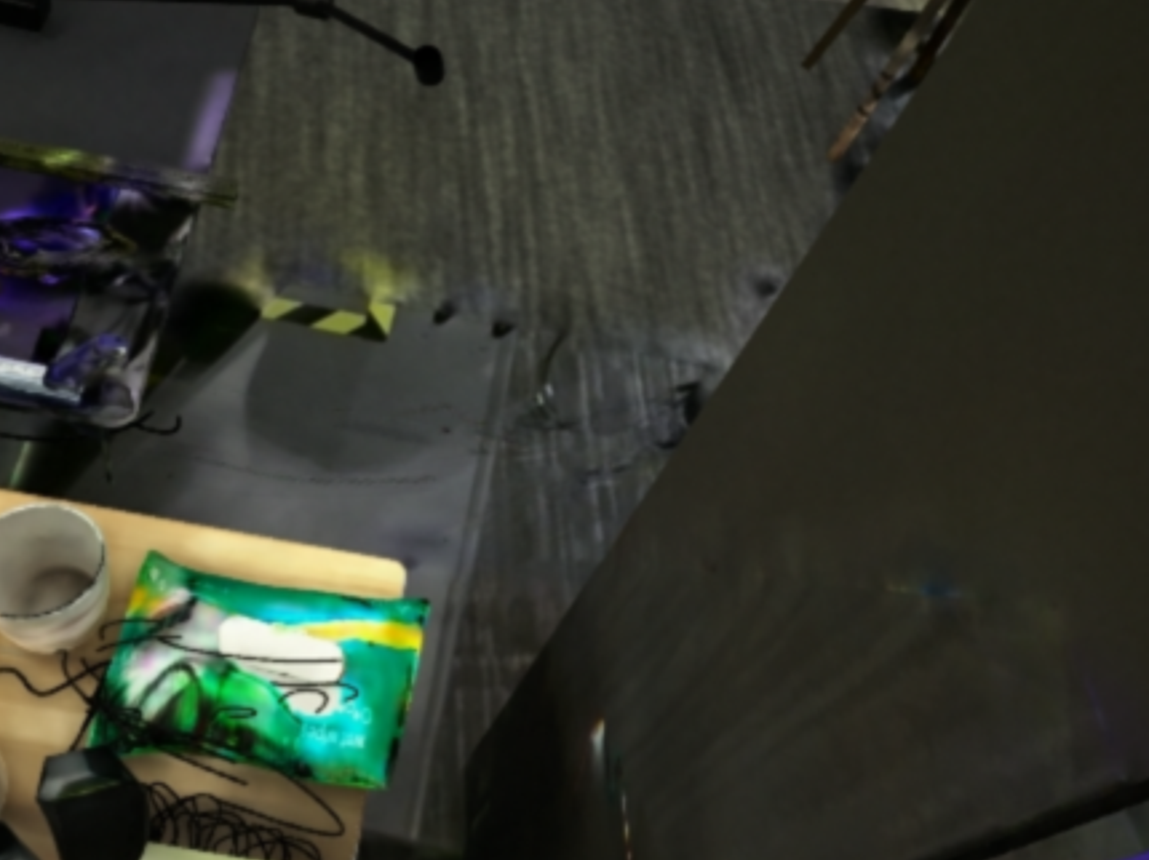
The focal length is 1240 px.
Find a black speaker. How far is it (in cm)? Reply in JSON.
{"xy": [100, 837], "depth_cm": 86.6}
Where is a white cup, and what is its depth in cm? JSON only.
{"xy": [54, 599], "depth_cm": 103.0}
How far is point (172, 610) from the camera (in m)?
1.017
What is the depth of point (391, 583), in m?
1.109
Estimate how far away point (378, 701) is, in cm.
101.9
